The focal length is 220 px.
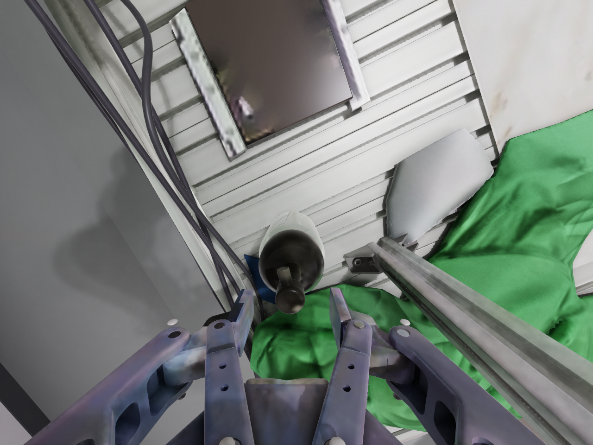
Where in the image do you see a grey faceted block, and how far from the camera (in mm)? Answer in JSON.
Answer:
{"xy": [445, 179], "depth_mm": 268}

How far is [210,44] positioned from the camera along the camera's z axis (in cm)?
24.6

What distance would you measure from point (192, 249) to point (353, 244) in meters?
0.221

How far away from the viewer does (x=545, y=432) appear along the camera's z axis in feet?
0.312

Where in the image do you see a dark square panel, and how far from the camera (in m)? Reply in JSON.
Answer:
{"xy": [269, 49], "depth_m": 0.247}

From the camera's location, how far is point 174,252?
1084 mm

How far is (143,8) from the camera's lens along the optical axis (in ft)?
0.818

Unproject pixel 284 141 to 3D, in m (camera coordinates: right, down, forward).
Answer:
(-0.015, -0.106, 0.290)

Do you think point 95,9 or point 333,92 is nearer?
point 95,9

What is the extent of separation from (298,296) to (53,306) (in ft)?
5.376

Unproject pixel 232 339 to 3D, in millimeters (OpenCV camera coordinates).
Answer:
(-28, 51, 97)

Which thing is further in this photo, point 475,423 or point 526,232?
point 526,232

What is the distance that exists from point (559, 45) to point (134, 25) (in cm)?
48.6

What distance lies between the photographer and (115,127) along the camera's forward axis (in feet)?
0.935

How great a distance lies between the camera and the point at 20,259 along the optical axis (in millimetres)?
1086

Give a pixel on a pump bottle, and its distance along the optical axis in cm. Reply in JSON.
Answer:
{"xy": [287, 270], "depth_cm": 14.0}

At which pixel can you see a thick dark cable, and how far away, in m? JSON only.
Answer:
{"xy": [99, 16], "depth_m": 0.183}

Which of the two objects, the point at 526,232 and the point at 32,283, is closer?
the point at 526,232

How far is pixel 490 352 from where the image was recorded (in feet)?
0.374

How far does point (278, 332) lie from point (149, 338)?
126.7 centimetres

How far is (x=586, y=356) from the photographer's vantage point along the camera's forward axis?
29.5cm
